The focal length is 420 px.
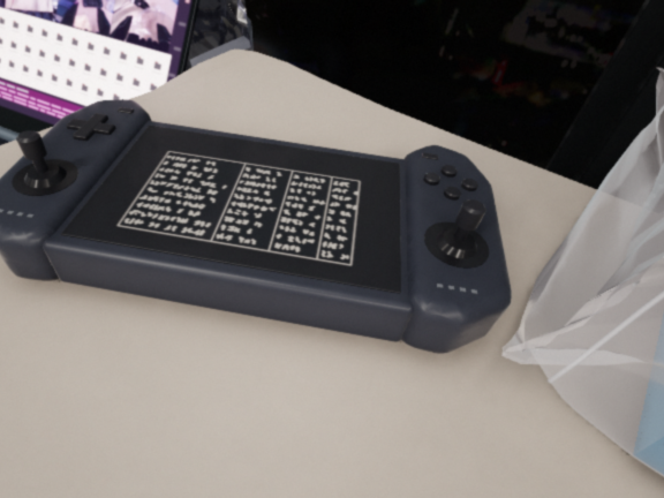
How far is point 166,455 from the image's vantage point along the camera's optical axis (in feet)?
0.415

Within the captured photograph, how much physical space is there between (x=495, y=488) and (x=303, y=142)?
0.652 ft

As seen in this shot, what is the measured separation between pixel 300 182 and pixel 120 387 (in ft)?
0.357

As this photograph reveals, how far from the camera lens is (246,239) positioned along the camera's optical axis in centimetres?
15.9

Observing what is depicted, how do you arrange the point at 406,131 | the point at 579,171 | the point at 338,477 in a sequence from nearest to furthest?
the point at 338,477 < the point at 406,131 < the point at 579,171

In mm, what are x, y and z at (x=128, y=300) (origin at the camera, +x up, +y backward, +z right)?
(-21, -163, -82)

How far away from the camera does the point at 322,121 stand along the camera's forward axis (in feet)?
0.915

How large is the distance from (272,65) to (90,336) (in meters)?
0.258

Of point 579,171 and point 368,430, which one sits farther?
point 579,171

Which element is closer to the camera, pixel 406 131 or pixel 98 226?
pixel 98 226

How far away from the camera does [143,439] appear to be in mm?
129

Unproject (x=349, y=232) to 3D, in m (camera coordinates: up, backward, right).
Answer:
(0.007, -0.170, 0.007)

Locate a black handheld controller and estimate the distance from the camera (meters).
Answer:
(113,196), 0.167 meters

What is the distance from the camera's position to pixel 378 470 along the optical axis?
0.437ft

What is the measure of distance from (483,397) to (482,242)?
5.8 cm

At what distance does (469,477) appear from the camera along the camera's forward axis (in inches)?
5.36

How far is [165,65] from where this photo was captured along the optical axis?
39.7cm

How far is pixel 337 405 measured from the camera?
0.479 ft
